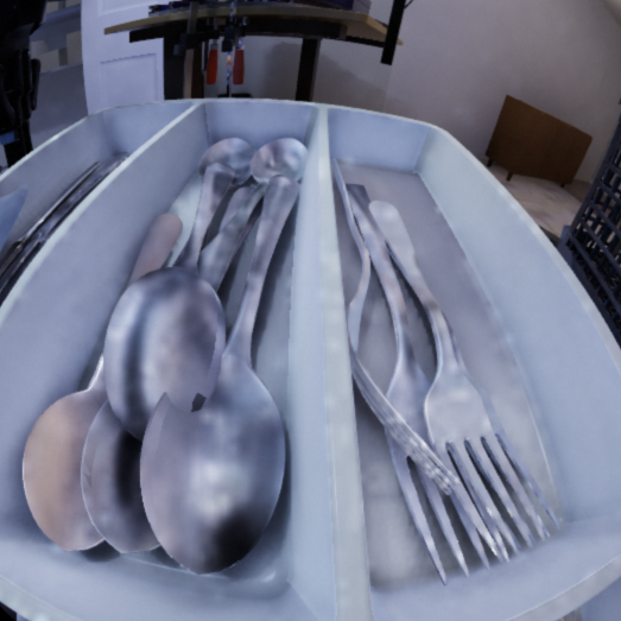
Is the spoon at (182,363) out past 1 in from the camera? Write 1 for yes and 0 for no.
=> 1
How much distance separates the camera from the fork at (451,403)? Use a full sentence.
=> The depth of the fork at (451,403) is 3.8 in.
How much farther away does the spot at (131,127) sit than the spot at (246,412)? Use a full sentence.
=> Compared with the spot at (246,412), the spot at (131,127) is farther from the lens by 4.3 in.
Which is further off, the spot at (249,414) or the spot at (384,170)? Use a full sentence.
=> When the spot at (249,414) and the spot at (384,170) are compared by camera distance, the farther is the spot at (384,170).
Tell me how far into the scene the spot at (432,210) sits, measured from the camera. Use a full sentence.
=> The spot at (432,210) has a depth from the camera of 7.6 in.
